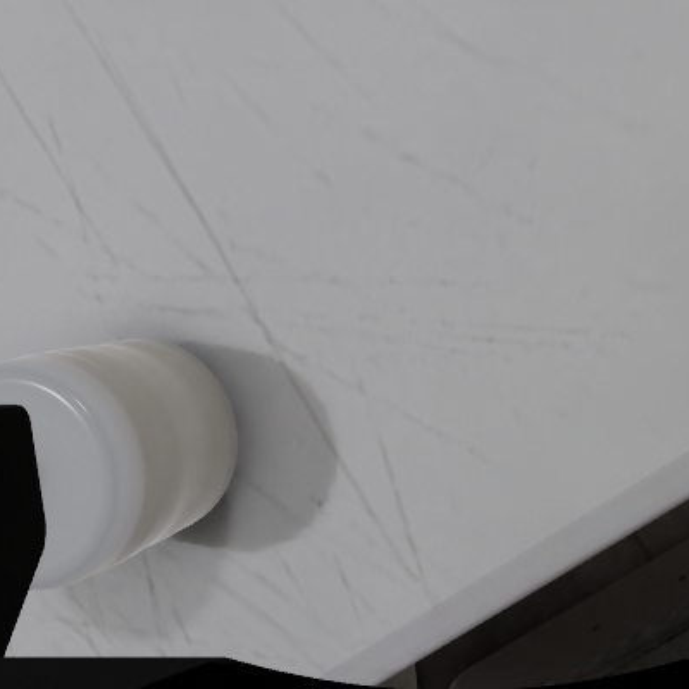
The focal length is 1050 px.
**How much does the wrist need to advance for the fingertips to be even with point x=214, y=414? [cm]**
around 15.8cm

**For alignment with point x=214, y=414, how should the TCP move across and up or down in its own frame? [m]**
0.060m to the left, then 0.064m down

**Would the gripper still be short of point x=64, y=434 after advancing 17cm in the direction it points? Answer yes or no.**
no

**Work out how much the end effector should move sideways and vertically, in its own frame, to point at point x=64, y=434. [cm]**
8.3cm to the left, then 5.2cm down

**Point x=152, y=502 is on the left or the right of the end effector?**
left

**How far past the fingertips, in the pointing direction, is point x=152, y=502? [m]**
around 0.123m

